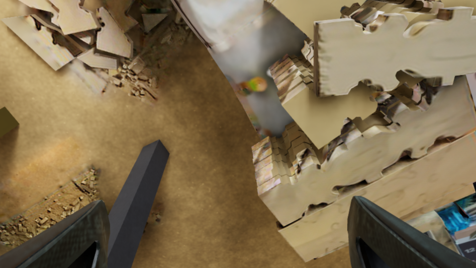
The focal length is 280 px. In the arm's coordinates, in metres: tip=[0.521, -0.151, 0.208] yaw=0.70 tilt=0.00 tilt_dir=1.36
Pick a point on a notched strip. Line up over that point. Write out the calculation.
Notched strip: pixel (456, 53)
Spot straight below the gripper: (227, 44)
Error right in the image: about 0.194 m
Error up in the image: about 0.016 m (measured parallel to the ground, though from here the point appears below the landing spot)
Image right, in the arm's axes = (cos(yaw), sin(yaw)) = (cos(0.70), sin(0.70)) = (0.765, 0.644)
Image up, in the arm's axes = (-sin(yaw), cos(yaw)) = (-0.644, 0.765)
Move = error right * image right + error up * image up = 0.194 * (0.765, 0.644) + 0.016 * (-0.644, 0.765) = (0.138, 0.137) m
New position = tip + move = (0.521, -0.151) + (0.138, 0.137) = (0.659, -0.014) m
Distance to move = sqrt(0.138^2 + 0.137^2) = 0.194 m
Lined up already (within 0.02 m)? 0.194 >= 0.02, so no
